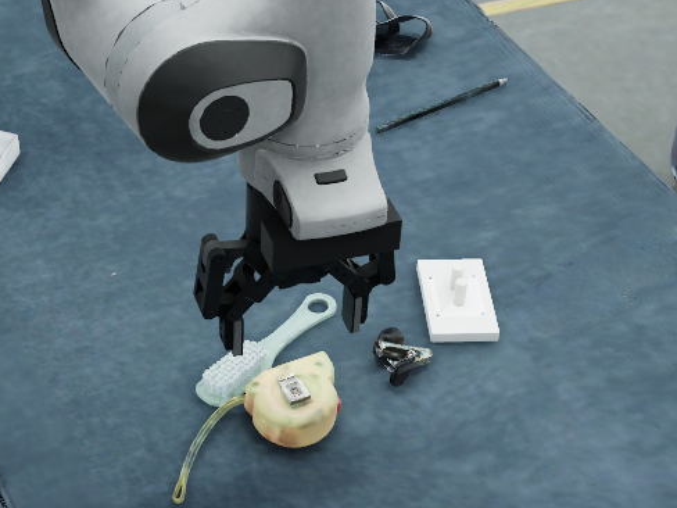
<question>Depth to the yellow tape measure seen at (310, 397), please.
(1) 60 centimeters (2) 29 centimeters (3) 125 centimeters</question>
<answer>(3) 125 centimeters</answer>
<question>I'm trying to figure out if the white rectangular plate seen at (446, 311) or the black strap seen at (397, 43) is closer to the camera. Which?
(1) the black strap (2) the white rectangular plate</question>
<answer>(2) the white rectangular plate</answer>
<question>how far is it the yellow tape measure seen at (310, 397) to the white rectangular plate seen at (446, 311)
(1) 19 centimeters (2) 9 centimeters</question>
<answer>(1) 19 centimeters</answer>
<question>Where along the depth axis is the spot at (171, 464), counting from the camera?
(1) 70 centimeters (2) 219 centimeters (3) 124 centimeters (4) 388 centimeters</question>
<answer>(3) 124 centimeters</answer>
